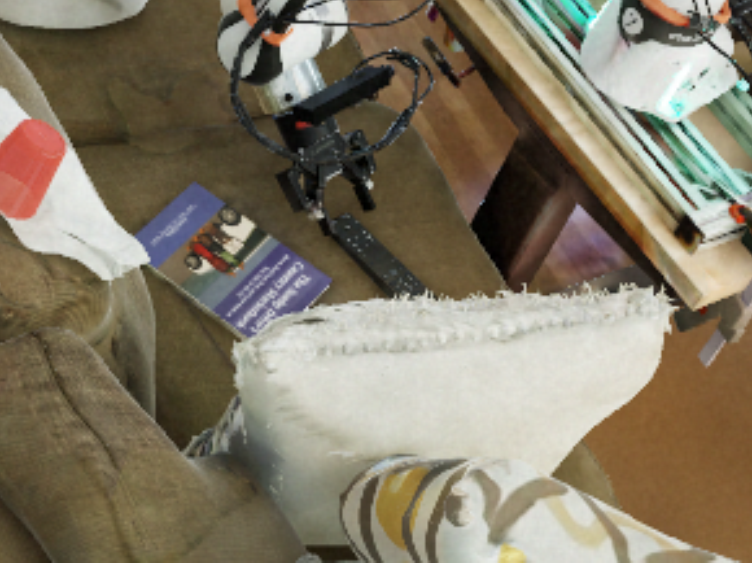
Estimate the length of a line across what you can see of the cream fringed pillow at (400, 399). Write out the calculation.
Actual size ≈ 49.1 cm
Opposite edges: (236, 457), (668, 306)
Size in the image = sqrt((668 - 236)^2 + (457 - 306)^2) = 458 px
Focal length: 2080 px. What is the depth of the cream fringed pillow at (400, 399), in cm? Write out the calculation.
Depth = focal length * actual size / size in the image = 2080 * 49.1 / 458 = 223.0 cm
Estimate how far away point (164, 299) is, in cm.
263.3
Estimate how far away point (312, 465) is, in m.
2.184
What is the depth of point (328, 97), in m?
2.637
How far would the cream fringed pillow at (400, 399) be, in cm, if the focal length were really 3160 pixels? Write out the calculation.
Depth = focal length * actual size / size in the image = 3160 * 49.1 / 458 = 338.8 cm
